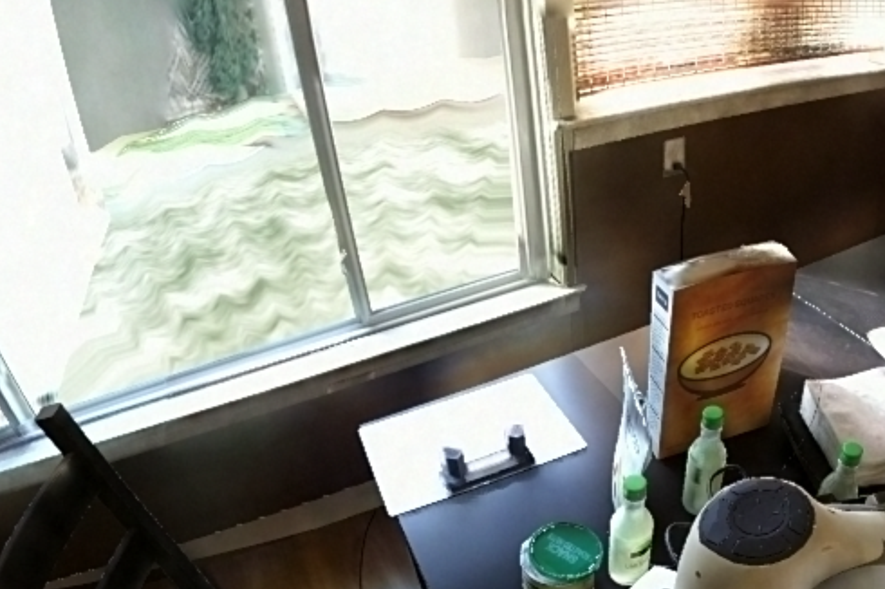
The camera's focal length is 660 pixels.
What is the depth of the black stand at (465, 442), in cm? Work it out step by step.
Physical size ≈ 30.0 cm
Endpoints: (374, 473), (559, 411)
Size in pixels = sqrt((559 - 374)^2 + (473 - 411)^2) = 195 px
Distance from the camera = focal length * physical size / size in pixels = 660 * 30.0 / 195 = 101.5 cm
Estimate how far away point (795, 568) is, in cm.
32.8
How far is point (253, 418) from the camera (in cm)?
153.0
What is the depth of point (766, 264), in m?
0.783
